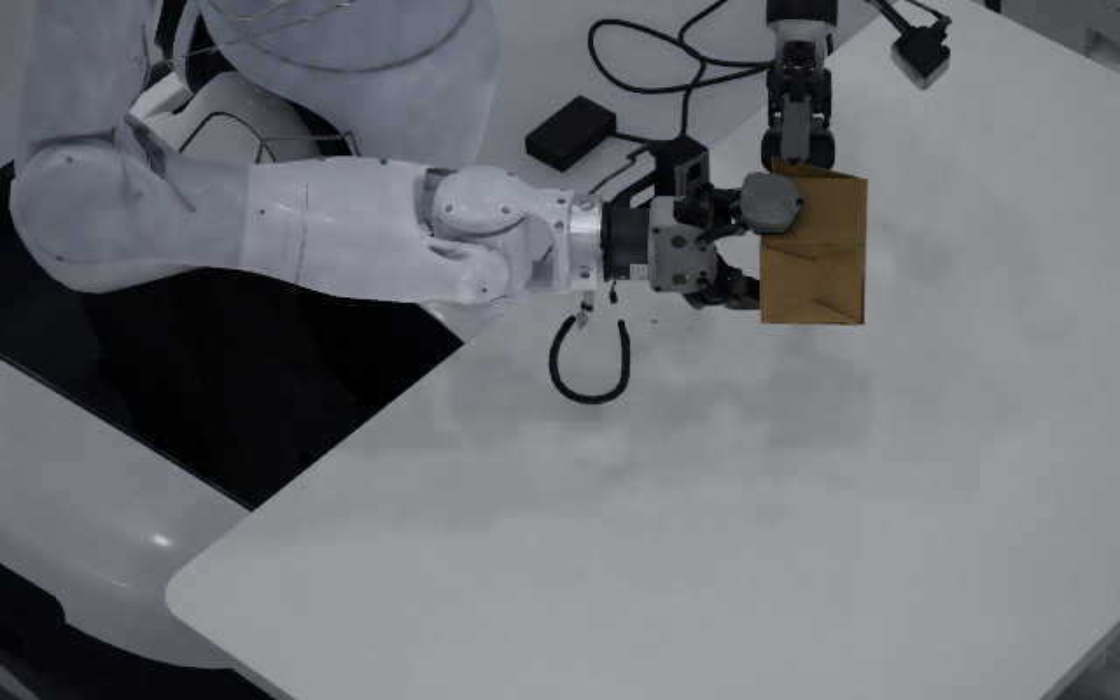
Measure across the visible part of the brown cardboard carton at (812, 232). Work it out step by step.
True size ≈ 12.5 cm
Edge pixels: (811, 323), (814, 166)
Size in pixels = √((814 - 811)² + (323 - 166)²) = 157 px
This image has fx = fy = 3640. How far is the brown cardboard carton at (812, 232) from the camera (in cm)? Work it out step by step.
Distance from the camera = focal length · true size / size in pixels = 3640 · 12.5 / 157 = 289.8 cm
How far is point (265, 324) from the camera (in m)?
3.579
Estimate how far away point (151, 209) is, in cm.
276.4
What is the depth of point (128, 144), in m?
2.774
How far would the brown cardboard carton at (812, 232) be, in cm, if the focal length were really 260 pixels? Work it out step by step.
Distance from the camera = focal length · true size / size in pixels = 260 · 12.5 / 157 = 20.7 cm
